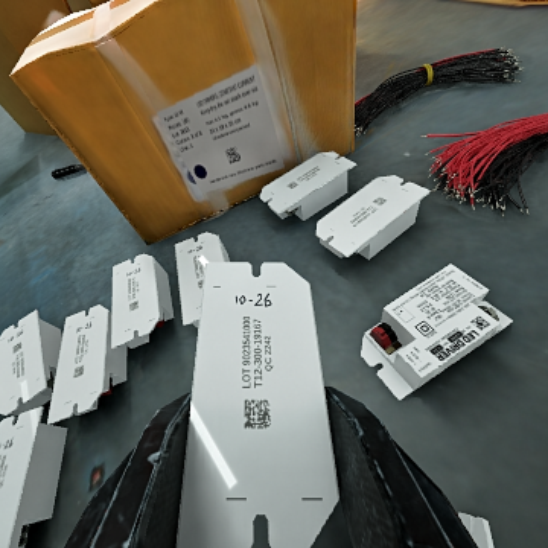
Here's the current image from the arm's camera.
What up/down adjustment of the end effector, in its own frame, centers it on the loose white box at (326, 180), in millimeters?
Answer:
Up: 75 mm.
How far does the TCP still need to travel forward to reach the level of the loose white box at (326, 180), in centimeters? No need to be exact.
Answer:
18 cm.
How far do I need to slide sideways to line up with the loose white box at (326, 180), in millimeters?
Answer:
Right: 64 mm.
